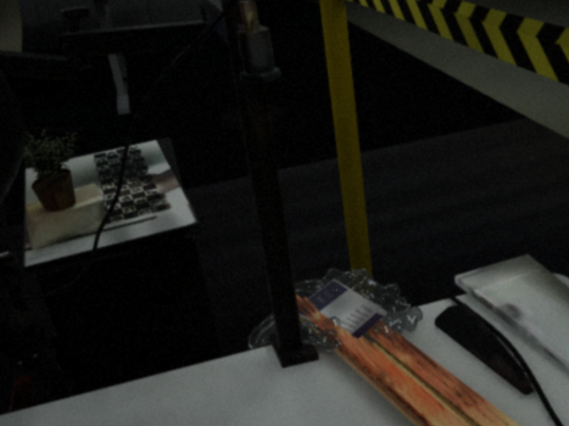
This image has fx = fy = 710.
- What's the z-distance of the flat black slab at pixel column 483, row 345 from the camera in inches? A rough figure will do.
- 27 inches
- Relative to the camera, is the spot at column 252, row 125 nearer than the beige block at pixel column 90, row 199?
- yes
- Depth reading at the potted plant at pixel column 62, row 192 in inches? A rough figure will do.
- 41 inches
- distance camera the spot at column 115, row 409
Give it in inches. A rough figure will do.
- 27 inches
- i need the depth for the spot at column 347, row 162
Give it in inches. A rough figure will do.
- 77 inches
